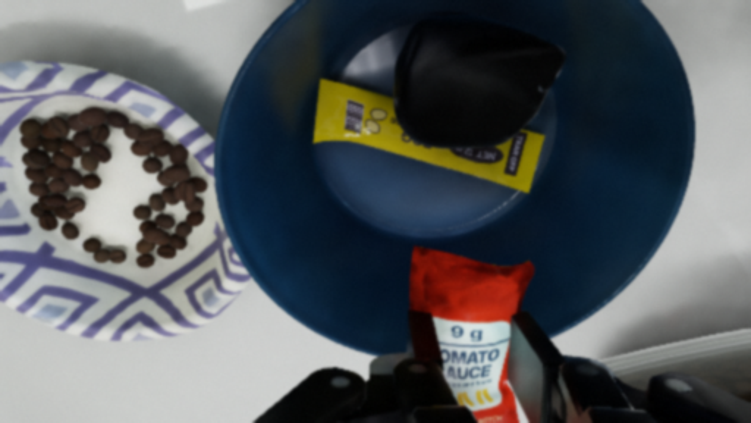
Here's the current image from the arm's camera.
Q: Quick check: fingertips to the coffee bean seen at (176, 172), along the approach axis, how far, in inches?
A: 3.4 inches.
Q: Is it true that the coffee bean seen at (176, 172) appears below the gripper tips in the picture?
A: No.
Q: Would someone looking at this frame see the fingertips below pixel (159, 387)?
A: No.
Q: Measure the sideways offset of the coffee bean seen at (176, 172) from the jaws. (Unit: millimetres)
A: Left by 126 millimetres.
